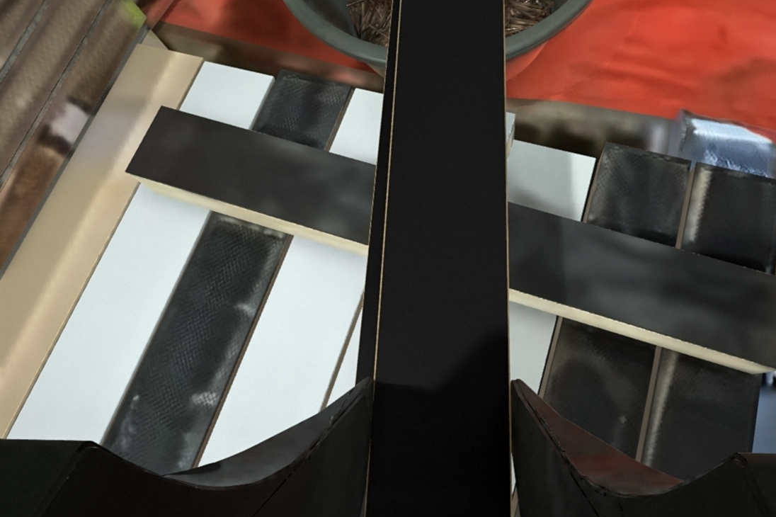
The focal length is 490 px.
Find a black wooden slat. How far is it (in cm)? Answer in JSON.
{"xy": [465, 450], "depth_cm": 13.5}
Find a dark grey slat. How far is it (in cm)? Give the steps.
Position in the image: (701, 303)
Edges: (631, 337), (657, 243)
Apparent size = √((657 − 631)² + (337 − 243)²) = 98 px
Real size ≈ 4.3 cm
Depth = focal length × real size / apparent size = 490 × 4.3 / 98 = 21.5 cm
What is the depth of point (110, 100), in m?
0.276
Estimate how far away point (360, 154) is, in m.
0.259
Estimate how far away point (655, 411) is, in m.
0.216
